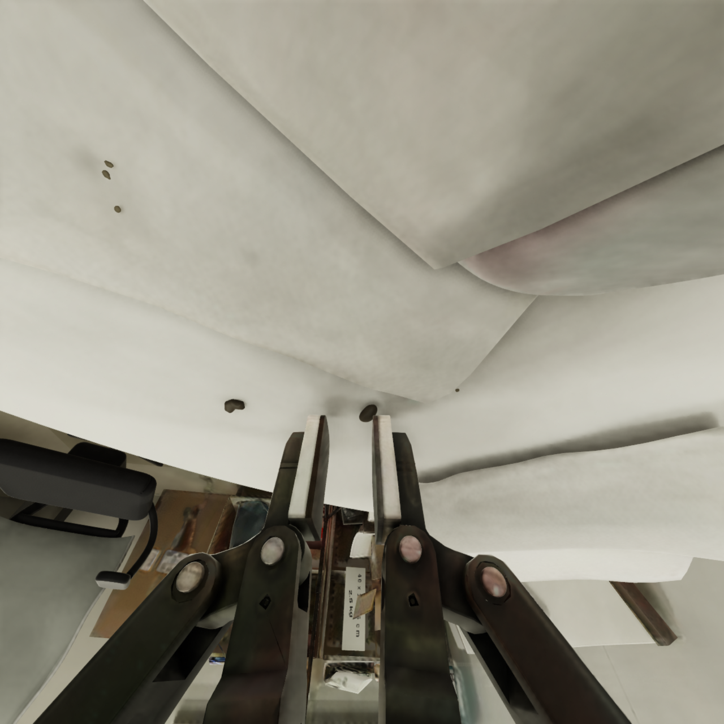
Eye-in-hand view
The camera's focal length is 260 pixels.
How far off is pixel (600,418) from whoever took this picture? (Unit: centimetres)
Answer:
11.2 cm
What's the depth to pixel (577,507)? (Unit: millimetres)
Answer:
110 mm
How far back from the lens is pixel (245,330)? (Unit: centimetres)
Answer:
5.7 cm
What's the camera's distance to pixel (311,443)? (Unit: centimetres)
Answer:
8.8 cm
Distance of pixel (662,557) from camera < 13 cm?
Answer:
no
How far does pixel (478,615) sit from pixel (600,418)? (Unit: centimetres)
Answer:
9.9 cm
